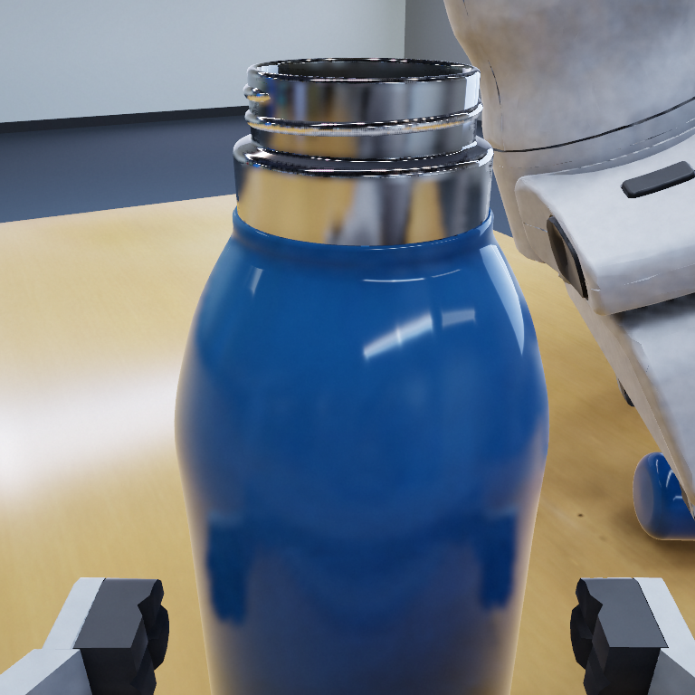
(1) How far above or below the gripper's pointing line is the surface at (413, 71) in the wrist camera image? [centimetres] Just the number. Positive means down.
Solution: -9.2
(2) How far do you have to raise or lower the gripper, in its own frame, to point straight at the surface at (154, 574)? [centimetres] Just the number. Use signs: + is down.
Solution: 14.3
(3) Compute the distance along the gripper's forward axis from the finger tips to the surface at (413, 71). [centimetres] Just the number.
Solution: 2.6
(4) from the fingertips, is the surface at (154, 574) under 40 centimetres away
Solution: yes
